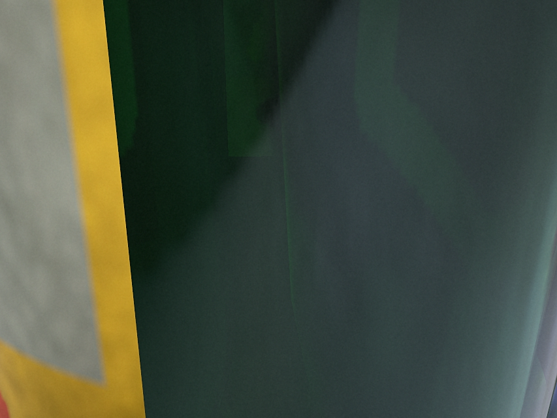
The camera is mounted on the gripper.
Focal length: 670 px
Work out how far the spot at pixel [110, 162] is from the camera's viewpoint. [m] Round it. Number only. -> 0.04
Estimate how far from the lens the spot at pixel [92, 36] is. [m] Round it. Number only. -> 0.03
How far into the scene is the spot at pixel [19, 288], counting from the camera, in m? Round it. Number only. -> 0.05
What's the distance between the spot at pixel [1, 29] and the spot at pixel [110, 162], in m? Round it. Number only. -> 0.01
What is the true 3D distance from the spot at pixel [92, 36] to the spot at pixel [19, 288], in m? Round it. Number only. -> 0.02
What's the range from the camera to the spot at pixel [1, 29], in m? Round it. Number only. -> 0.04
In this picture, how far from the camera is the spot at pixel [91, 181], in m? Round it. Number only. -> 0.04
